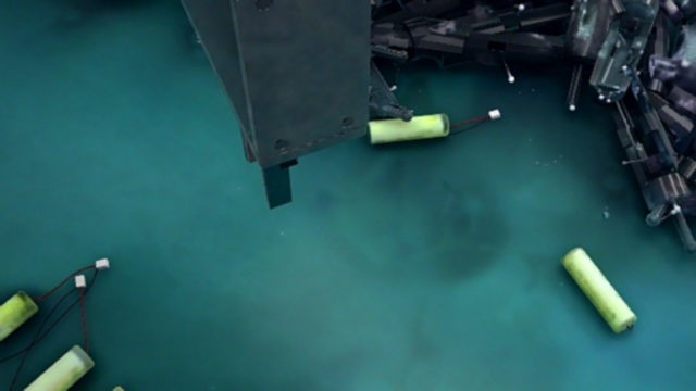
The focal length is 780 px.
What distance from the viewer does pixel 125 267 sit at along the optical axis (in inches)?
17.81

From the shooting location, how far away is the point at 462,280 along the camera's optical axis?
0.457 metres

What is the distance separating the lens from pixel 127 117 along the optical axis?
511 mm

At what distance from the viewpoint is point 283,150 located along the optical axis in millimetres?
277

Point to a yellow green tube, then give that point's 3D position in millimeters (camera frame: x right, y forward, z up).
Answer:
[600,294], at (143, 441, -56)

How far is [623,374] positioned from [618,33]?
235 mm

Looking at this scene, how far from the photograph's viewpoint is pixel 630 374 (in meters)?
0.430

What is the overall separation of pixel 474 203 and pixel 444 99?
0.084 metres

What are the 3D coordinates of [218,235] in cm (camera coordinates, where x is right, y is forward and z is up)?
(-7.8, 46.7, -2.4)

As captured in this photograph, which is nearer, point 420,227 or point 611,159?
point 420,227

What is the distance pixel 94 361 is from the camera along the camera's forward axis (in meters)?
0.422

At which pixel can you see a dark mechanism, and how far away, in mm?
(532, 21), 532 mm

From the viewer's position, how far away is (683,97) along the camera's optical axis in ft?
1.671

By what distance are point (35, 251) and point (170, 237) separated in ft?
0.255

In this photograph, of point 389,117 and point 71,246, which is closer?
point 71,246

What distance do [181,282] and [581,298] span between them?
232mm

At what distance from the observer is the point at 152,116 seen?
1.680 feet

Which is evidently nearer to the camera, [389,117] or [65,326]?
[65,326]

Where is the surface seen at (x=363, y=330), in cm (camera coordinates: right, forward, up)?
(0.9, 43.7, -7.6)
